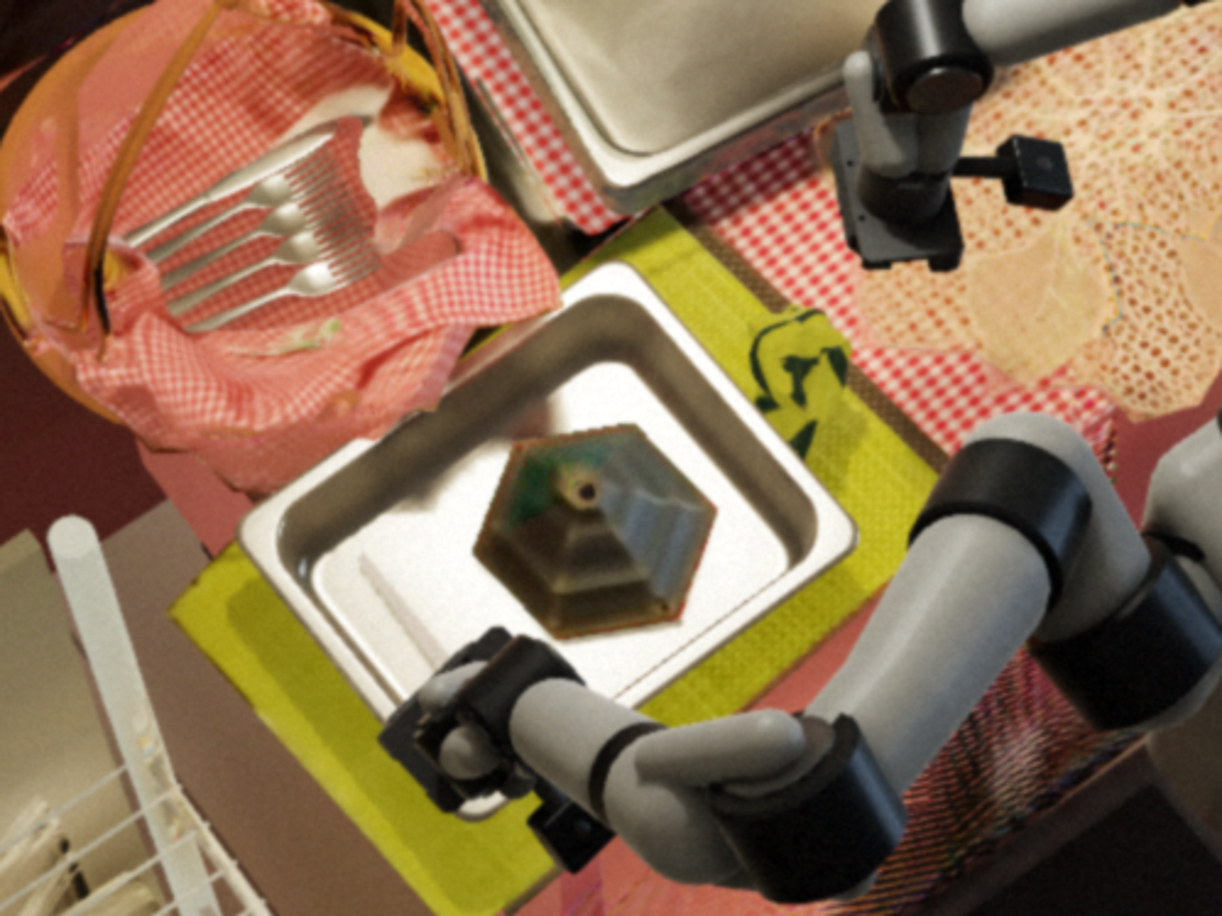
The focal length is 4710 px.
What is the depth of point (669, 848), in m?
2.432
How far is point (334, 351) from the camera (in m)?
3.086
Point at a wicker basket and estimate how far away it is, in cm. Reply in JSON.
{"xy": [37, 162], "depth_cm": 316.8}
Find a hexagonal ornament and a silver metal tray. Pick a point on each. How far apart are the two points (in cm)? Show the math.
Hexagonal ornament: pixel (608, 520), depth: about 305.4 cm
Silver metal tray: pixel (295, 540), depth: about 308.3 cm
Gap in the image plane: about 20.5 cm
Depth gap = 308.3 - 305.4 = 2.9 cm
Distance = sqrt(gap in the image plane^2 + depth gap^2) = sqrt(20.5^2 + 2.9^2) = 20.7 cm
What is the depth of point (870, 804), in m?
2.383
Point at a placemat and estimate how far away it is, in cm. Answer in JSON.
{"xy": [699, 224], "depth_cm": 319.8}
